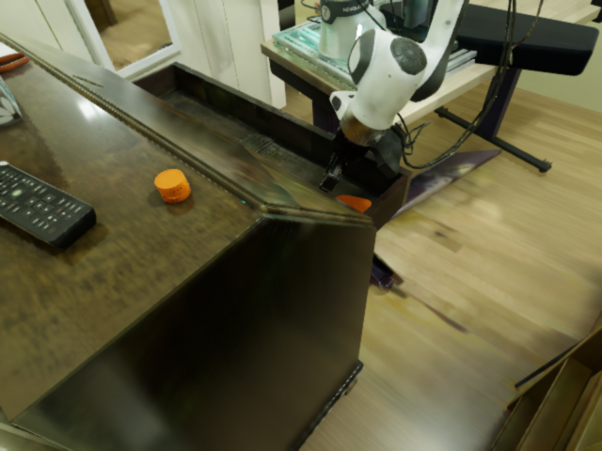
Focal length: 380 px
The range offset of the pliers at (13, 65) beyond the orange disc at (168, 181) is 24.1cm.
The distance of the pliers at (13, 65) from the spot at (233, 223) is about 56.5cm.
From the lens, the spot at (534, 344) is about 135.1cm away.
The distance between the lens and the black remote control at (61, 224) is 38.1cm.
Measured from the camera, the farther of the dark brown wooden furniture at (200, 149) and the spot at (436, 180) is the spot at (436, 180).
Between the spot at (272, 352) and the spot at (256, 26), the one more in the foreground is the spot at (272, 352).
The distance separating the black remote control at (61, 224) and the spot at (436, 180) is roughly 173.5cm.
